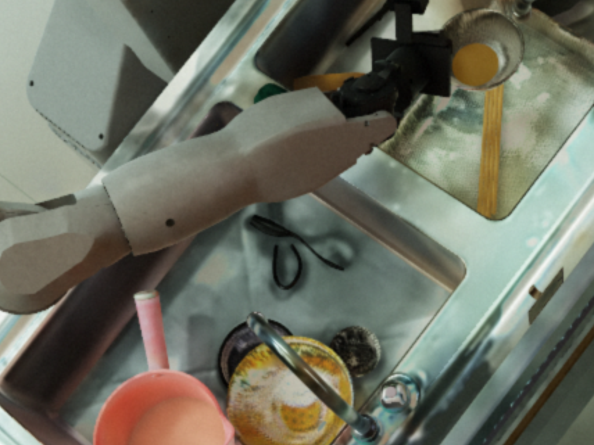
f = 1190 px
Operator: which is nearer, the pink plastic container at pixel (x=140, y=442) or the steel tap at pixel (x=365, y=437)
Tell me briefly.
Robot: The steel tap, I think.
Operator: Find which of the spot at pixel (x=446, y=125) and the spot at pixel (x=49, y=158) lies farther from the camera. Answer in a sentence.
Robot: The spot at pixel (x=49, y=158) is farther.
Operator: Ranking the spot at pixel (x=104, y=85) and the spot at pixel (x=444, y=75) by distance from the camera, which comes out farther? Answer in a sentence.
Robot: The spot at pixel (x=104, y=85) is deeper.
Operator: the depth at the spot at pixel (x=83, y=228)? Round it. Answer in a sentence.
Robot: Its depth is about 1.3 m.
